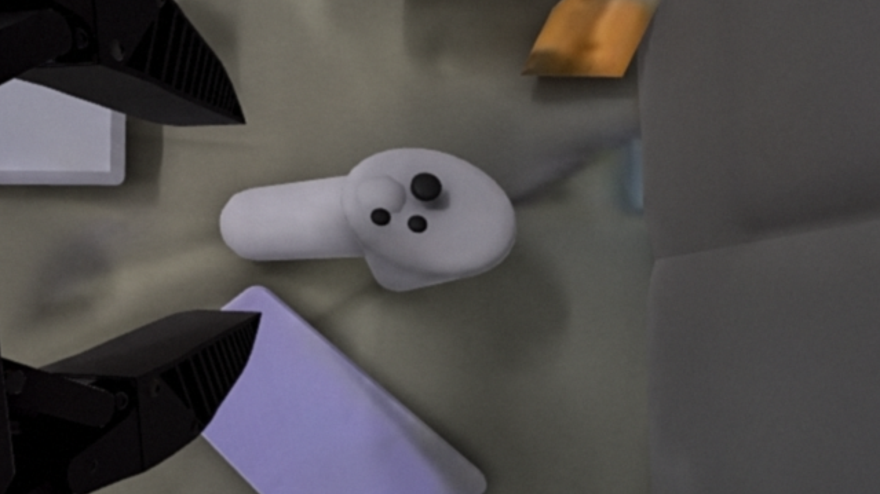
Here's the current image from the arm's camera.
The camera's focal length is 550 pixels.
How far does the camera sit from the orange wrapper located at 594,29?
29.9 cm

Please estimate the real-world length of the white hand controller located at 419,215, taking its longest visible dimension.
12.3 cm

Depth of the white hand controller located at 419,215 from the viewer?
22.9 cm

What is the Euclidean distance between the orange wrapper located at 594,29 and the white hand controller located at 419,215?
16.1 cm

